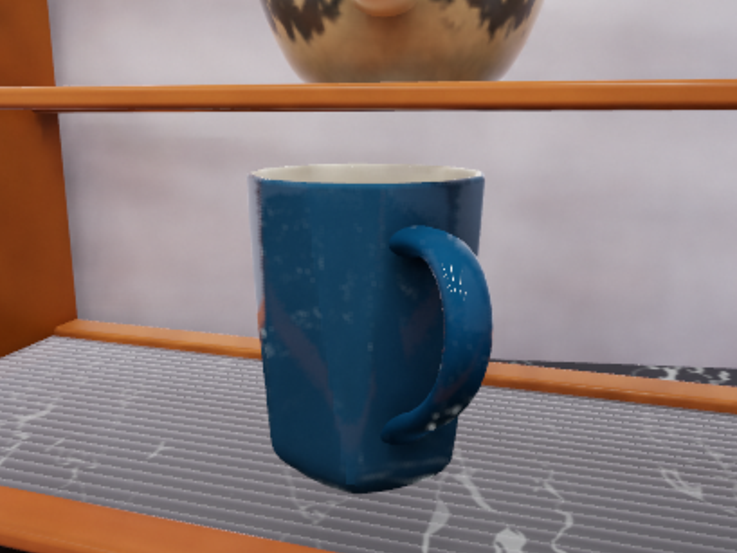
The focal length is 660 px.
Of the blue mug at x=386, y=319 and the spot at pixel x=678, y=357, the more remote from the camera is the spot at pixel x=678, y=357.
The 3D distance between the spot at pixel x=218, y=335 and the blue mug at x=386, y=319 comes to 8.1 inches.
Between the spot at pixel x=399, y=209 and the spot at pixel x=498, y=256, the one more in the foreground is the spot at pixel x=399, y=209.
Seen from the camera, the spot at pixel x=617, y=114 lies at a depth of 14.7 inches.
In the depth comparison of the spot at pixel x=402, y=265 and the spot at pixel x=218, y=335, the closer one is the spot at pixel x=402, y=265.
